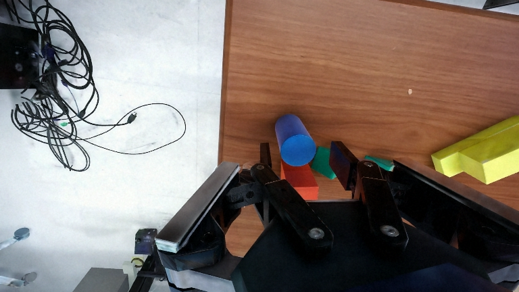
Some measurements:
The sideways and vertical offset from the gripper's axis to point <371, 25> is 0.071 m right and 0.096 m up.
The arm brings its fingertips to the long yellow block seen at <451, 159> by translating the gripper 0.180 m right, 0.035 m down and 0.049 m forward.
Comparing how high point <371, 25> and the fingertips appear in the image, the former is higher.
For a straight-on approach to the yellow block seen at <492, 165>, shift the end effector 0.192 m right and 0.026 m down.
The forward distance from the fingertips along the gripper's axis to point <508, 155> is 0.020 m.
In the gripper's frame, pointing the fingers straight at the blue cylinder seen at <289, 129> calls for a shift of 0.005 m left and 0.012 m up.
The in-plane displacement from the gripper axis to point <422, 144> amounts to 0.155 m right and 0.023 m down.
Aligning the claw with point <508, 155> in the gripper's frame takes 0.202 m right and 0.015 m down.
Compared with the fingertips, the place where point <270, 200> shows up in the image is lower.
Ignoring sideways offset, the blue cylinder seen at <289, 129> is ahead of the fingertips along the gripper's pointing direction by 0.019 m.
